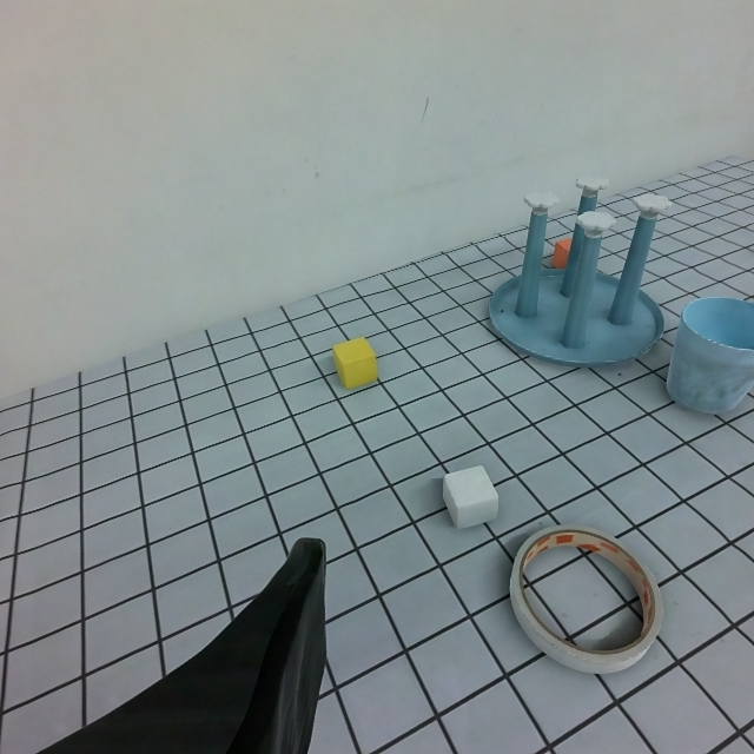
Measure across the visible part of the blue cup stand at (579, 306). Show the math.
True size ≈ 14.5 cm
Endpoints: (561, 365), (608, 213)
Apparent size = sqrt((608 - 561)^2 + (365 - 213)^2) = 159 px
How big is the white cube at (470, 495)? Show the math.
True size ≈ 4.1 cm
Endpoints: (463, 470), (478, 524)
Apparent size = sqrt((478 - 463)^2 + (524 - 470)^2) = 56 px
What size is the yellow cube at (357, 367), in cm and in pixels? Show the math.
True size ≈ 4.6 cm
Endpoints: (348, 340), (363, 383)
Apparent size = sqrt((363 - 348)^2 + (383 - 340)^2) = 46 px
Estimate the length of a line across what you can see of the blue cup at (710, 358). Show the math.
True size ≈ 10.2 cm
Endpoints: (710, 296), (710, 414)
Apparent size = 414 - 296 = 118 px
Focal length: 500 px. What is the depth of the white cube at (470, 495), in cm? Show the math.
Depth = focal length * true size / apparent size = 500 * 4.1 / 56 = 36.6 cm
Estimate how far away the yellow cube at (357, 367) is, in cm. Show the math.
Depth = focal length * true size / apparent size = 500 * 4.6 / 46 = 50.0 cm
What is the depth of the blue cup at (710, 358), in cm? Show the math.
Depth = focal length * true size / apparent size = 500 * 10.2 / 118 = 43.2 cm
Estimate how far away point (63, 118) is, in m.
0.434
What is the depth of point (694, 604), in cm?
32.4
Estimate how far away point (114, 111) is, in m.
0.448
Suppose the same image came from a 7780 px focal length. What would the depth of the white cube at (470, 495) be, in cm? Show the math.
Depth = focal length * true size / apparent size = 7780 * 4.1 / 56 = 569.6 cm
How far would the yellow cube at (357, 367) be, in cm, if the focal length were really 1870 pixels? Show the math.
Depth = focal length * true size / apparent size = 1870 * 4.6 / 46 = 187.0 cm
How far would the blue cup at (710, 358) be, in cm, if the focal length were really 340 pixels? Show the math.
Depth = focal length * true size / apparent size = 340 * 10.2 / 118 = 29.4 cm
